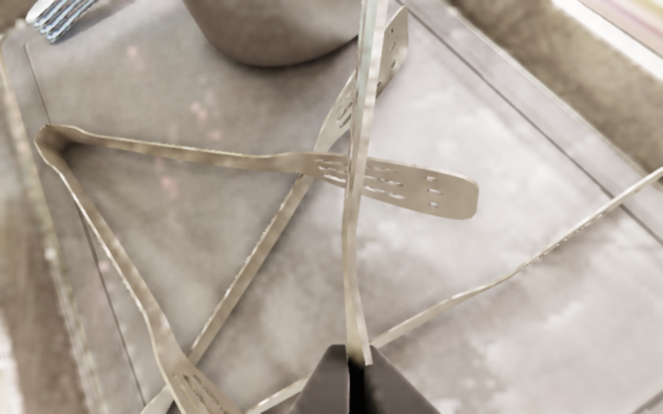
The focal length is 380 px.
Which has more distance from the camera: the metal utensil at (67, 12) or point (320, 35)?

metal utensil at (67, 12)

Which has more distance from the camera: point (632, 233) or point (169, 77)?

point (169, 77)

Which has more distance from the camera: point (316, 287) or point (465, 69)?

point (465, 69)

